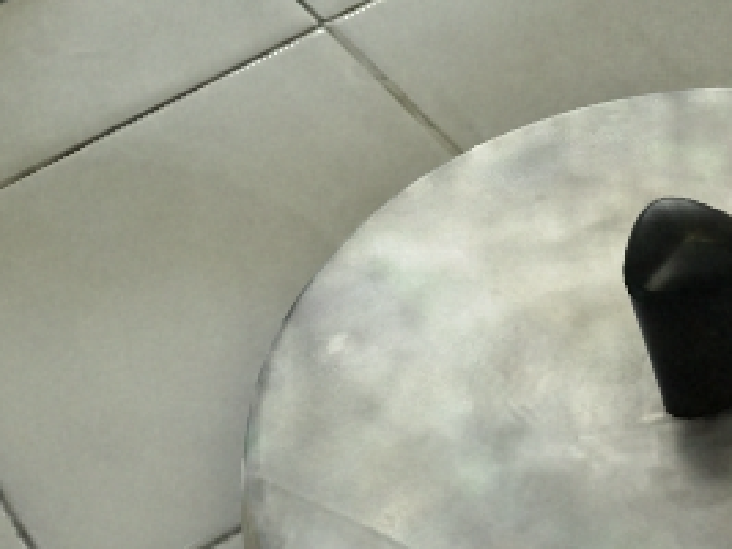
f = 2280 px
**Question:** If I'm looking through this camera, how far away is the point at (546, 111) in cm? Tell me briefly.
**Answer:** Close to 46 centimetres.

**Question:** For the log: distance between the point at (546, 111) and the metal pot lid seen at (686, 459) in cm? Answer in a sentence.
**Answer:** It comes to 12 centimetres.

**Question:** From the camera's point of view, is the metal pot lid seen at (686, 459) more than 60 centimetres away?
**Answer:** No

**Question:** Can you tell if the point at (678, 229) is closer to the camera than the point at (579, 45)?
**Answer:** Yes

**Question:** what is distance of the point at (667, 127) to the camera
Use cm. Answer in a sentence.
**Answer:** It's about 41 centimetres away.

